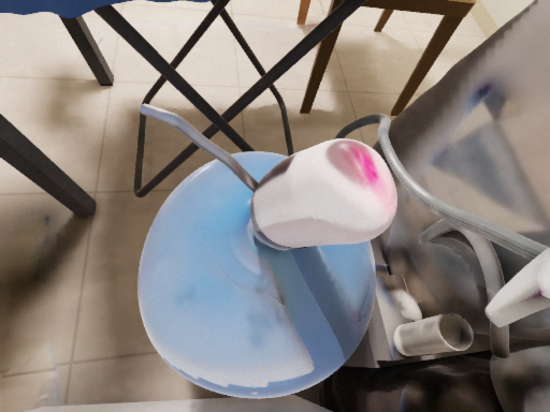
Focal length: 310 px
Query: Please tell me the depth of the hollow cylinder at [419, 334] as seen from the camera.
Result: 372 mm.
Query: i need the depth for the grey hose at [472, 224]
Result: 271 mm.
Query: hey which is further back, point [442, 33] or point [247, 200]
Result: Point [442, 33].
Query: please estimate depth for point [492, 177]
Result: 353 mm.
